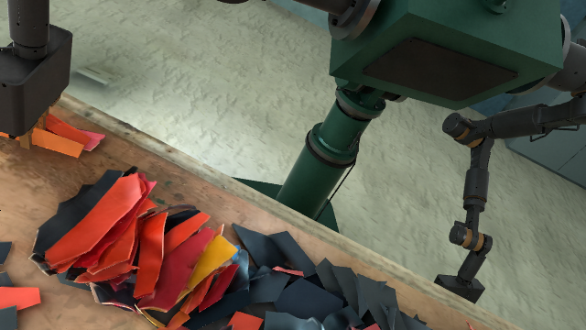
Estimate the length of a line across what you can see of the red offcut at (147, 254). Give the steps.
Real span ≈ 3.2 cm
Endpoints: (139, 254), (162, 256)
Span in pixels = √((162 − 139)² + (256 − 254)²) = 23 px
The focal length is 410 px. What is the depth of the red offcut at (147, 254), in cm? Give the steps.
Distance from the camera = focal length × real span ÷ span in pixels = 410 × 3.2 ÷ 23 = 57.0 cm
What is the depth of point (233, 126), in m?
2.086
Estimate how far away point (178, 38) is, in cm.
246.6
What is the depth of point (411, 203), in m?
2.190
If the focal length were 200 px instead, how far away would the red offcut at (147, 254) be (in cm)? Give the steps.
Distance from the camera = focal length × real span ÷ span in pixels = 200 × 3.2 ÷ 23 = 27.8 cm
